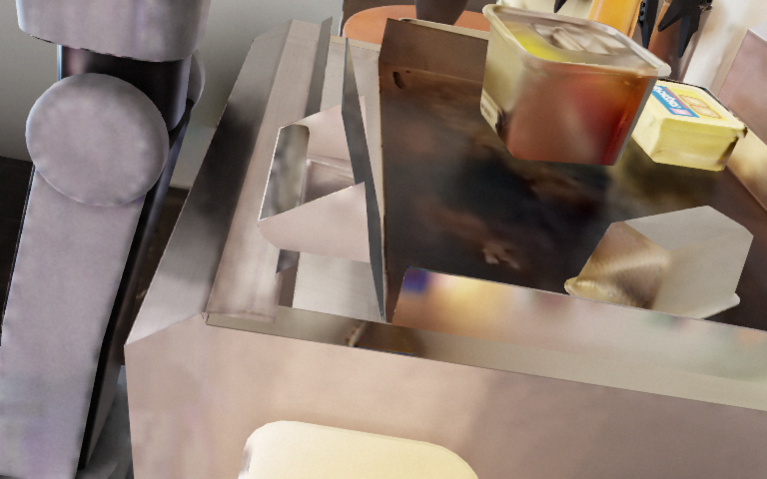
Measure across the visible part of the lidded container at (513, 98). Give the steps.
Actual size ≈ 16.5 cm
Opposite edges: (483, 80), (634, 129)
Size in pixels = √((634 - 483)² + (129 - 80)²) = 159 px
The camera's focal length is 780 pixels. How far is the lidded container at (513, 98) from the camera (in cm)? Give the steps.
Distance from the camera = focal length × actual size / size in pixels = 780 × 16.5 / 159 = 80.9 cm
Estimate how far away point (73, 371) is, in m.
0.999
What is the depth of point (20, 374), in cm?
100.0
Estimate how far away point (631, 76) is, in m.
0.739
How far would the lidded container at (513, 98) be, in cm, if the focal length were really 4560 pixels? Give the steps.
Distance from the camera = focal length × actual size / size in pixels = 4560 × 16.5 / 159 = 473.2 cm
